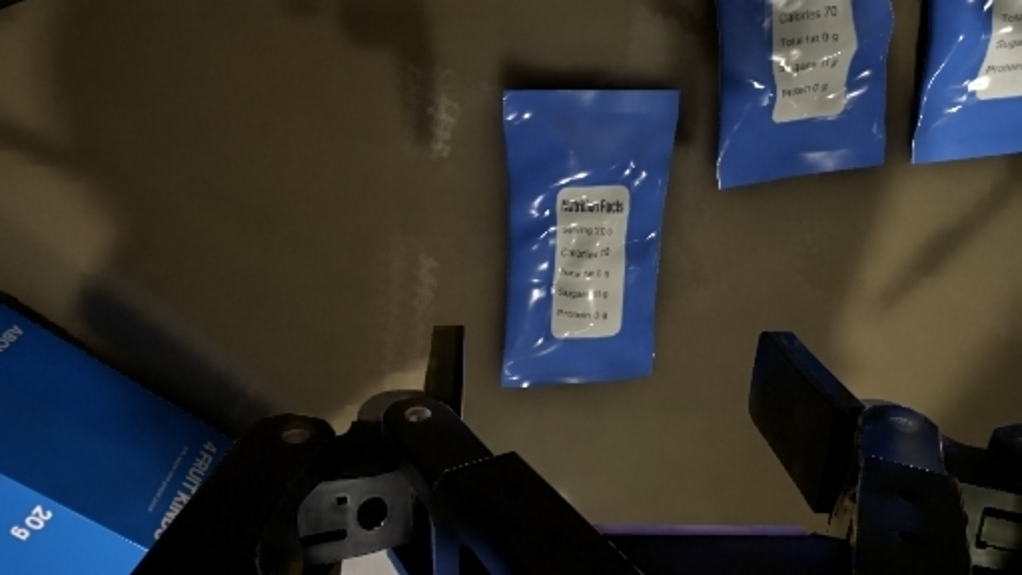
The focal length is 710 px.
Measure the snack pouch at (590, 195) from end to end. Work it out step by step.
Actual size ≈ 8.9 cm
Opposite edges: (589, 380), (591, 89)
Size in pixels = √((591 − 589)² + (380 − 89)²) = 291 px
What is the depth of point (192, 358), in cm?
22.4
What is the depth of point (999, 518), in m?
0.112
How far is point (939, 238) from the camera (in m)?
0.222
